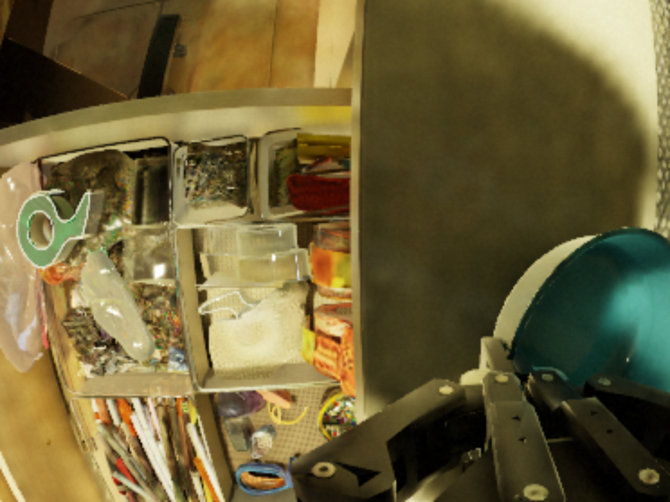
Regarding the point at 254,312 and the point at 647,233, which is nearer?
the point at 647,233

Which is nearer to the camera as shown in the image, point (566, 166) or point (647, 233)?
point (647, 233)

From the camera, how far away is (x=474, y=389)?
11.5 centimetres

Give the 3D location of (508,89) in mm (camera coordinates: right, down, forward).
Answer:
(84, -85, 178)

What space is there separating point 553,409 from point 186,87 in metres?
1.17

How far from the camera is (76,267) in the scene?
1.061ft

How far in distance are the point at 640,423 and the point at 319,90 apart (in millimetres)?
239

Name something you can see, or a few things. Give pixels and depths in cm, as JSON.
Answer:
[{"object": "clear plastic container", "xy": [280, 242], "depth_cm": 31.3}, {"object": "blue scissors", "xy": [267, 488], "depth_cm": 39.8}]

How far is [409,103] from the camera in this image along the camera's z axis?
17.6 cm

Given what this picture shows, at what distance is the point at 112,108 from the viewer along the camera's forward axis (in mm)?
227

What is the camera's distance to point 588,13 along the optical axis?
173 mm

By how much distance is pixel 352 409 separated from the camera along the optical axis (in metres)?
0.37

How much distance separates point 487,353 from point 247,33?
114.1 centimetres

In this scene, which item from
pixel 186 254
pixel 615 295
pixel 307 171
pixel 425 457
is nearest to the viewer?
pixel 425 457

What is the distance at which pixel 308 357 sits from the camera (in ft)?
1.14

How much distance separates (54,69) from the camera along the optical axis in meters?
0.46

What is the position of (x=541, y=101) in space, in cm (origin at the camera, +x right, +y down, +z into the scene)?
(10.4, -8.2, 18.0)

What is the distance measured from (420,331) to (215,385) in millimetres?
243
